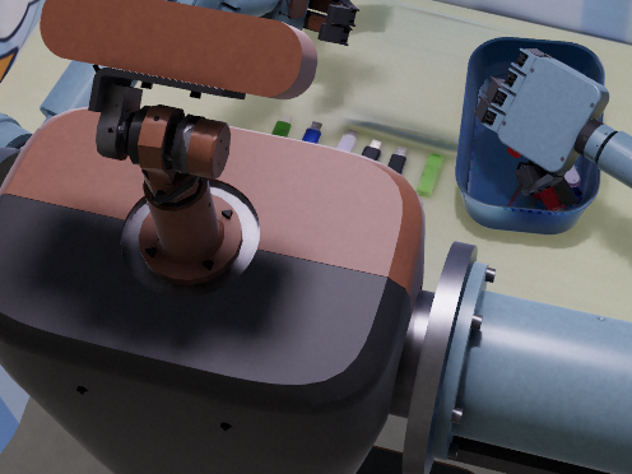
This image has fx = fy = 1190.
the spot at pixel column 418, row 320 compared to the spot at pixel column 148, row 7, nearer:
The spot at pixel column 148, row 7
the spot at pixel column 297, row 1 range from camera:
138.3 cm
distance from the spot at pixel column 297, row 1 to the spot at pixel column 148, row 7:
73.9 cm
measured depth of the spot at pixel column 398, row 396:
80.2 cm
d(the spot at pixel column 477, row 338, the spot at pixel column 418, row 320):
4.2 cm
